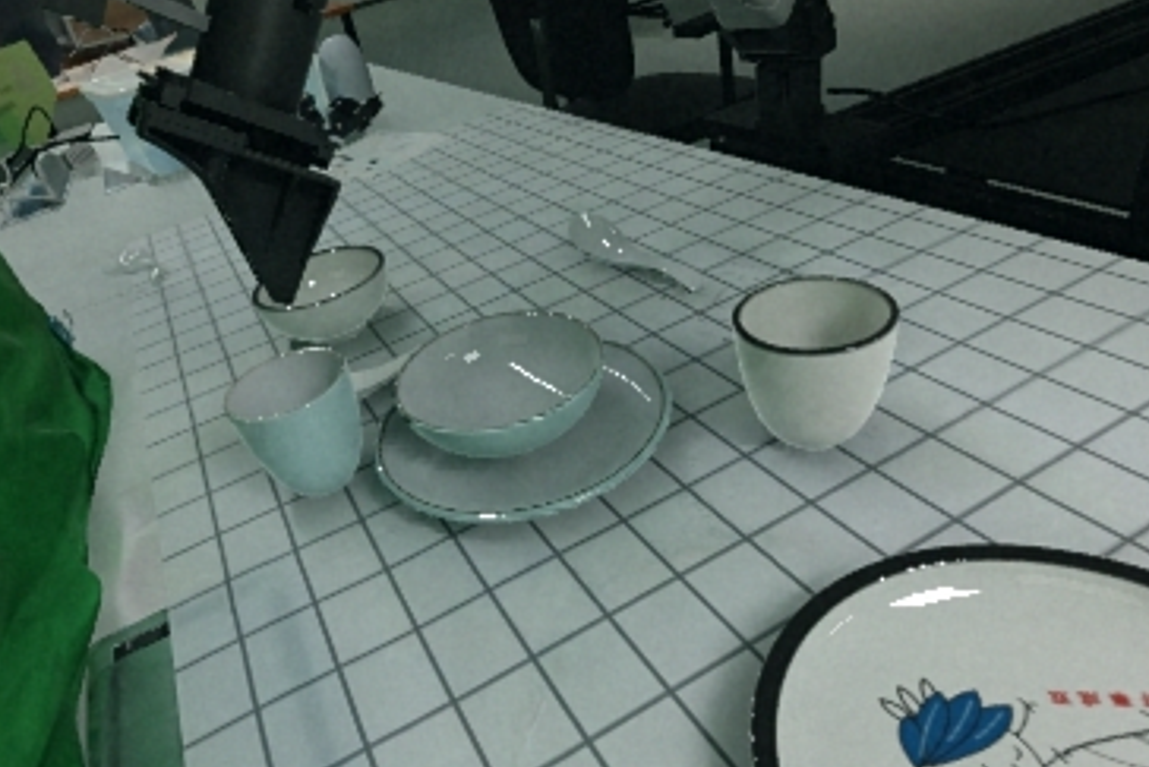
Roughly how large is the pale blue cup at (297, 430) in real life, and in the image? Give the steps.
Actual size ≈ 9.1 cm
Edge pixels: (278, 353), (313, 495)
Apparent size = √((313 - 278)² + (495 - 353)²) = 146 px
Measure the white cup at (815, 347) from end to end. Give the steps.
Actual size ≈ 9.3 cm
Edge pixels: (815, 275), (815, 451)
Apparent size = 451 - 275 = 176 px
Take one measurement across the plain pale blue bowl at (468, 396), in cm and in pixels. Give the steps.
Actual size ≈ 12.2 cm
Edge pixels: (398, 410), (605, 359)
Apparent size = √((605 - 398)² + (410 - 359)²) = 213 px
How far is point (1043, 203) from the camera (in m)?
0.666
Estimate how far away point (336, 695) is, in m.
0.347
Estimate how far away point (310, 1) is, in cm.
38.8
